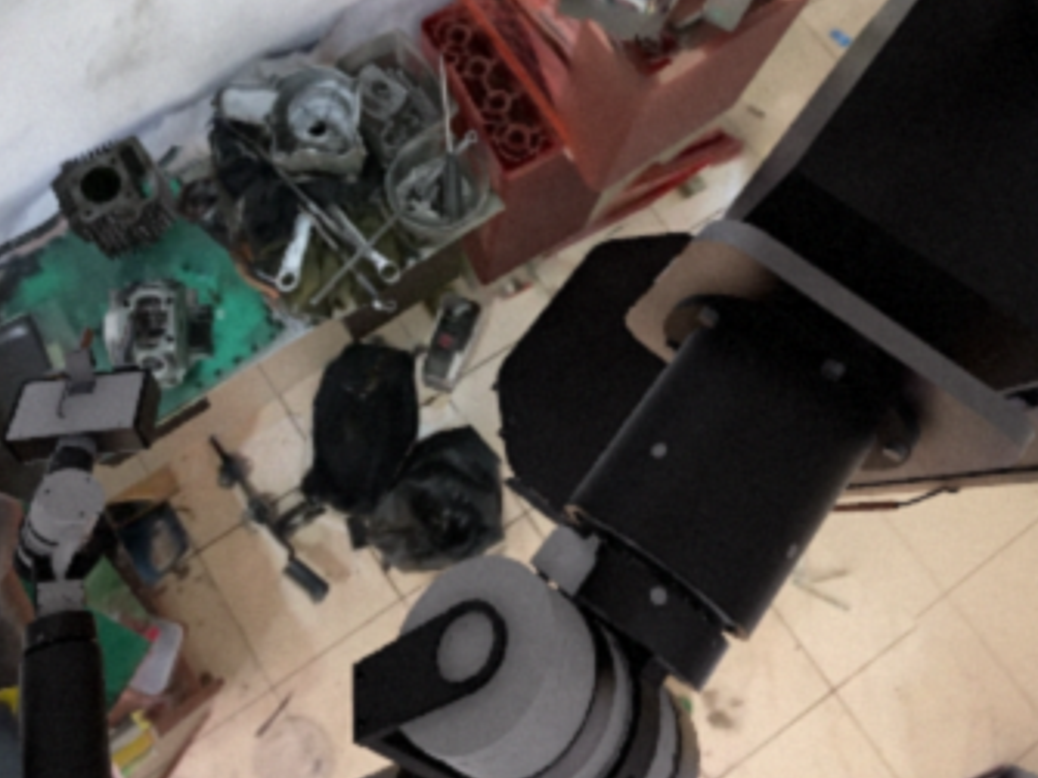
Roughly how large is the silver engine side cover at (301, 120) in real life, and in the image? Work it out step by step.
Physical size ≈ 17.2 cm
Opposite edges: (226, 120), (358, 120)
Apparent size = 358 − 226 = 132 px
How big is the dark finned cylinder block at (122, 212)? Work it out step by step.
Physical size ≈ 14.4 cm
Opposite edges: (92, 152), (143, 253)
Apparent size = √((143 − 92)² + (253 − 152)²) = 113 px
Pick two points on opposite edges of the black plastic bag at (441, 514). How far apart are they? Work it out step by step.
Physical size ≈ 27.9 cm
Opposite edges: (393, 564), (498, 458)
Apparent size = √((498 − 393)² + (564 − 458)²) = 149 px
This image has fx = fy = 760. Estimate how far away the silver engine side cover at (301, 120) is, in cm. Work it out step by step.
Distance from the camera = focal length × physical size / apparent size = 760 × 17.2 / 132 = 99.0 cm
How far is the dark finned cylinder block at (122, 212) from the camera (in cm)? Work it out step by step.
Distance from the camera = focal length × physical size / apparent size = 760 × 14.4 / 113 = 96.8 cm
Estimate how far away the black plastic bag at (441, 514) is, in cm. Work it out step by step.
Distance from the camera = focal length × physical size / apparent size = 760 × 27.9 / 149 = 142.3 cm
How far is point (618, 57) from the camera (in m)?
0.85
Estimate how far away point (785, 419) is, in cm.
39.4
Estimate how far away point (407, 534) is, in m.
1.36
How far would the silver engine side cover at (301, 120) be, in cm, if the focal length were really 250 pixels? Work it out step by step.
Distance from the camera = focal length × physical size / apparent size = 250 × 17.2 / 132 = 32.6 cm
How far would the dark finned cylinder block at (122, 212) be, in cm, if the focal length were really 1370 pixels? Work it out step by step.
Distance from the camera = focal length × physical size / apparent size = 1370 × 14.4 / 113 = 174.6 cm
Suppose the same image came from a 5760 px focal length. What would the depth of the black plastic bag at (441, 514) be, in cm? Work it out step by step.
Distance from the camera = focal length × physical size / apparent size = 5760 × 27.9 / 149 = 1078.6 cm
